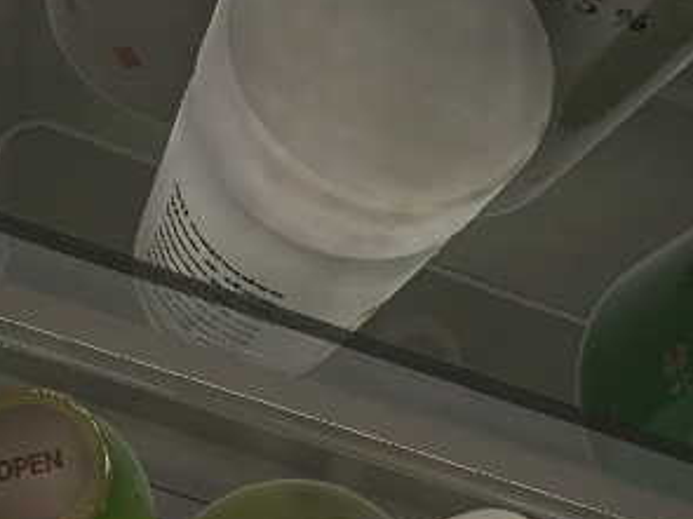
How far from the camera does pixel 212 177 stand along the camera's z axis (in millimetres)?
162

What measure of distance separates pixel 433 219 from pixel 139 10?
7.4 centimetres

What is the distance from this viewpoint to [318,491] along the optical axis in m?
0.33

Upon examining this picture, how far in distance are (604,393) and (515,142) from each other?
0.283 ft

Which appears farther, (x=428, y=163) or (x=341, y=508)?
(x=341, y=508)

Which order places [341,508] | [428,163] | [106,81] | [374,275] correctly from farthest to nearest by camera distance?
[341,508] → [106,81] → [374,275] → [428,163]

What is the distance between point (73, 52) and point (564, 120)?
90 mm

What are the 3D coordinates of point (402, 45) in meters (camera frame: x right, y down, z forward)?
(0.007, -0.026, 0.148)

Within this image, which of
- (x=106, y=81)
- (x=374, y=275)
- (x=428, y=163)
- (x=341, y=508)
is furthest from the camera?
(x=341, y=508)

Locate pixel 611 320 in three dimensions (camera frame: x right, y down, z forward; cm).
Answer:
(5.0, 1.1, 22.4)

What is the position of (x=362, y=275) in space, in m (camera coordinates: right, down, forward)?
(0.002, 0.002, 0.166)

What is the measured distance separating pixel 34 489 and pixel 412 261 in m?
0.08

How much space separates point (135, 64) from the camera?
0.684 ft

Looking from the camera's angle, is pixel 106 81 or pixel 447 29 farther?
pixel 106 81

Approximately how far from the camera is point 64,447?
0.20m

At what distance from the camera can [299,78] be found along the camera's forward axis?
0.14 metres

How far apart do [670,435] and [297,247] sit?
80 millimetres

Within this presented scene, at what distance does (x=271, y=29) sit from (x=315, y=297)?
44 mm

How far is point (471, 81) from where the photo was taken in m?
0.15

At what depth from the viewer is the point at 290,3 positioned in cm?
14.5

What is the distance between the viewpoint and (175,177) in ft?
0.57

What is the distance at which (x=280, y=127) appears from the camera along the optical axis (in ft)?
0.46
